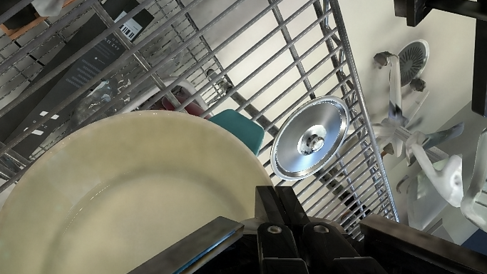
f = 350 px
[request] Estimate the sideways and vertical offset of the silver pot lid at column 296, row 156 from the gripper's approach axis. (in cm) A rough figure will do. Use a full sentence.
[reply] To line the gripper up with the silver pot lid at column 296, row 156 in its own frame, it should move 6 cm right and 4 cm down.
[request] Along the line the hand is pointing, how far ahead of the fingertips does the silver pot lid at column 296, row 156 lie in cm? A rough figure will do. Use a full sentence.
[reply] The along-axis distance from the fingertips to the silver pot lid at column 296, row 156 works out to 18 cm.
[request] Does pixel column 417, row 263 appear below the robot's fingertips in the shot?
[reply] Yes.
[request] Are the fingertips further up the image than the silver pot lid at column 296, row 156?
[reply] No.
